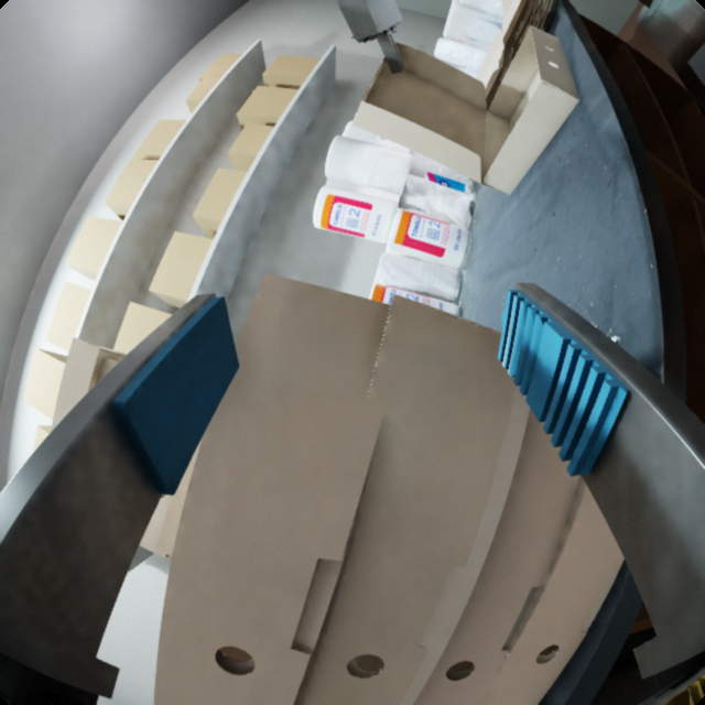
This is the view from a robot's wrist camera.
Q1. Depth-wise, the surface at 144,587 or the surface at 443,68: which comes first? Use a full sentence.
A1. Between the surface at 144,587 and the surface at 443,68, the one closer to the camera is the surface at 443,68.

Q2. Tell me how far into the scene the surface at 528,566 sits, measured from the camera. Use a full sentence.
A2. Relative to the camera, the surface at 528,566 sits at a depth of 0.13 m.

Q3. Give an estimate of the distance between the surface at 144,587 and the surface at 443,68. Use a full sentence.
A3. The surface at 144,587 and the surface at 443,68 are 1.89 m apart.

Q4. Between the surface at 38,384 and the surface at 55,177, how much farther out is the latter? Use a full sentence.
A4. Seen from the camera, the surface at 55,177 lies further off than the surface at 38,384 by about 0.17 m.

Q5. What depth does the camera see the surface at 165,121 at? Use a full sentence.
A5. Looking through the camera, the surface at 165,121 is about 1.12 m away.

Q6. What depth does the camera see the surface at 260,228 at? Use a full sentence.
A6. From the lens, the surface at 260,228 is about 1.21 m away.

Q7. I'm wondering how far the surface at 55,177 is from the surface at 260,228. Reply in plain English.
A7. Straight-line distance, the surface at 260,228 to the surface at 55,177: 1.15 m.

